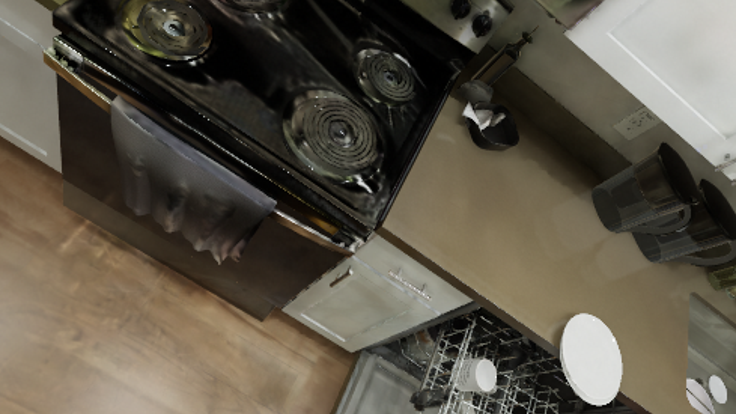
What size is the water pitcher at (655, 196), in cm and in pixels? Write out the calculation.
Physical span ≈ 27.0 cm
Edges: (608, 229), (690, 174)
Span in the image = sqrt((690 - 608)^2 + (229 - 174)^2) = 99 px
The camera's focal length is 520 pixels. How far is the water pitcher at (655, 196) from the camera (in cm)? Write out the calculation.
Depth = focal length * physical span / span in the image = 520 * 27.0 / 99 = 141.8 cm
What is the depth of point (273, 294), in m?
1.62
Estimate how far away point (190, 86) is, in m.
1.07
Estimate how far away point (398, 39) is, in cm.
144.9
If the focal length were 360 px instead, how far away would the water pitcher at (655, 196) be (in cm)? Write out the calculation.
Depth = focal length * physical span / span in the image = 360 * 27.0 / 99 = 98.2 cm
